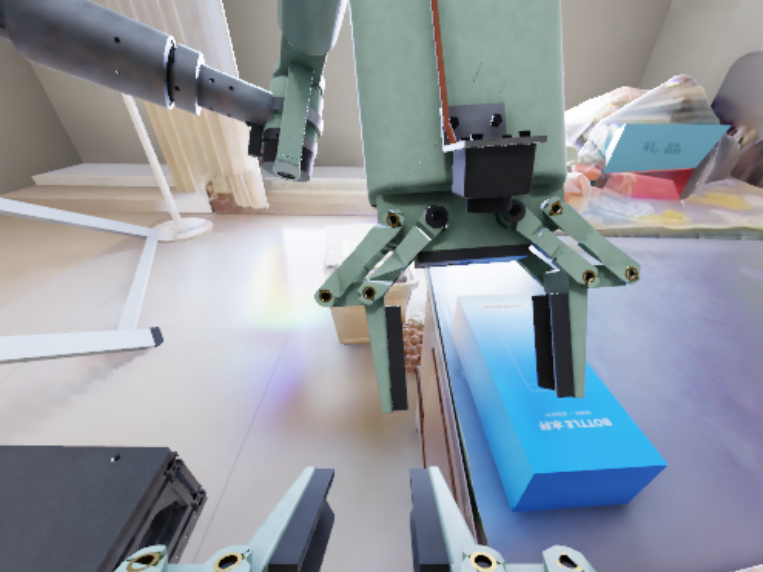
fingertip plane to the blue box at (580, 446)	54 millimetres.
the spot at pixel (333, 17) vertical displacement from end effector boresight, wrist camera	352 millimetres up.
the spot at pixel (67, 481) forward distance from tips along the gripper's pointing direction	232 millimetres.
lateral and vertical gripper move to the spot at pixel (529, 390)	103 millimetres to the right / 22 millimetres up.
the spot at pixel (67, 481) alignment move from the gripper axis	366 millimetres to the left / 115 millimetres down.
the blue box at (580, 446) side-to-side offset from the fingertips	118 millimetres to the right.
